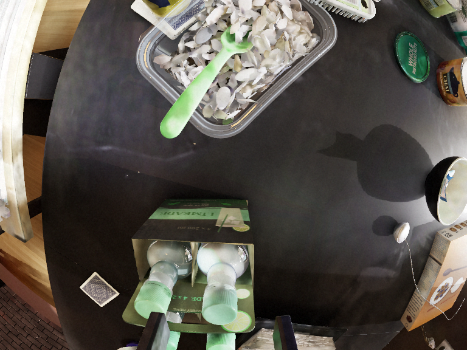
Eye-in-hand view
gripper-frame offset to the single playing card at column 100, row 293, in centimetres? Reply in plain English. Go 25.9cm to the left, 20.5cm down and 18.7cm forward.
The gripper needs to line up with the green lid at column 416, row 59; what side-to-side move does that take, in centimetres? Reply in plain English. Around 30.3cm to the right.
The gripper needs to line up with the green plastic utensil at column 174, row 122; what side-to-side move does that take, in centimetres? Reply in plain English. Around 4.6cm to the left.
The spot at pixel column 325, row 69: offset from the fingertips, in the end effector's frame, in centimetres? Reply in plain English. The hand-frame displacement from the fingertips to the spot at pixel column 325, row 69 is 12.7cm to the right, 18.1cm up and 18.8cm forward.
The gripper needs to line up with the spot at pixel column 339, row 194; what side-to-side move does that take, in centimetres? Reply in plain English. Around 15.9cm to the right.
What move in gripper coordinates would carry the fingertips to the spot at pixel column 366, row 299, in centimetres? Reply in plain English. In the tool frame, the offset from the fingertips to the spot at pixel column 366, row 299 is 28.6cm to the right, 22.9cm down and 18.9cm forward.
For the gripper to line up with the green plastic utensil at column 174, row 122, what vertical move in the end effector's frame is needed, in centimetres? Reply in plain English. Approximately 10.7cm up.
